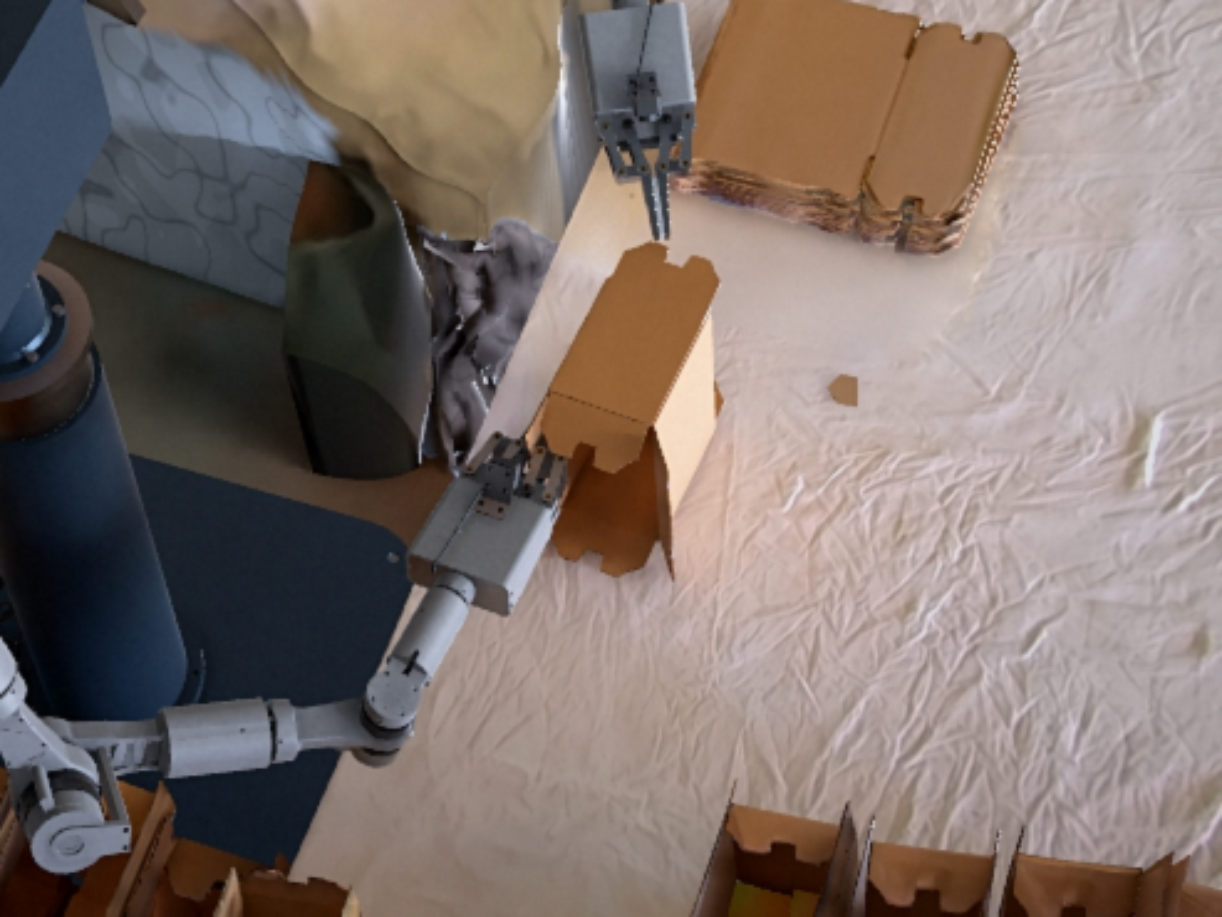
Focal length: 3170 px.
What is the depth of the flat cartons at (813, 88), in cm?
313.7
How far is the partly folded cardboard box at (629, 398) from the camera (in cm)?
296.8
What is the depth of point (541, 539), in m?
2.739
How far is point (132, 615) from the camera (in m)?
3.180
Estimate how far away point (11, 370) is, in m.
2.845
